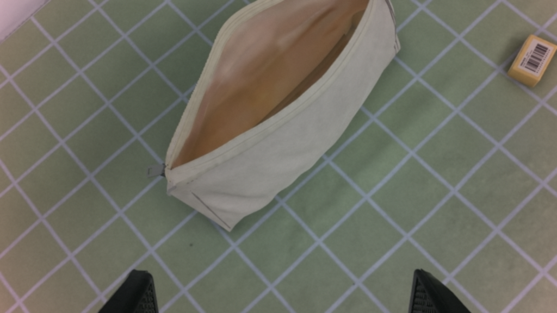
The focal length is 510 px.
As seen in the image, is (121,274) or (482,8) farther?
(482,8)

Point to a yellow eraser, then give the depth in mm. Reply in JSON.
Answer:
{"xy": [533, 62], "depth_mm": 376}

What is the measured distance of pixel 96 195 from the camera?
1.297 ft

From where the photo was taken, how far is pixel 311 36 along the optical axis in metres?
0.370

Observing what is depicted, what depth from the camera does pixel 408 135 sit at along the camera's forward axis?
1.260 ft

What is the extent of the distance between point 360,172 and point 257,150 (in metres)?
0.117

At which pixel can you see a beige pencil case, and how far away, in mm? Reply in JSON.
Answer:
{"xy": [226, 146], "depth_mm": 283}

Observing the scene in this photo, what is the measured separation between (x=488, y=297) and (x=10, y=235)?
0.354 metres

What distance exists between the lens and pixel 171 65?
16.59 inches

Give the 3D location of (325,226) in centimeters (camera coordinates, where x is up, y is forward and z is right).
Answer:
(-5.1, 37.1, 3.4)

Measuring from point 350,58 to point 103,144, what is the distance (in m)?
0.218

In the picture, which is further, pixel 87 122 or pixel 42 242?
pixel 87 122

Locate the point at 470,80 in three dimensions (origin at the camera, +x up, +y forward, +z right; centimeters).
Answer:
(5.8, 39.2, 14.7)

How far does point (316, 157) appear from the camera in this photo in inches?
13.26

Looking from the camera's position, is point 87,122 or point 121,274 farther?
point 87,122

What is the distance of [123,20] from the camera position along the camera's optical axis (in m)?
0.439

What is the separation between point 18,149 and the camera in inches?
16.28

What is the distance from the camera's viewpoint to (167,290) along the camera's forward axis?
0.369 metres

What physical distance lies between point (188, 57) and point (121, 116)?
7.3cm
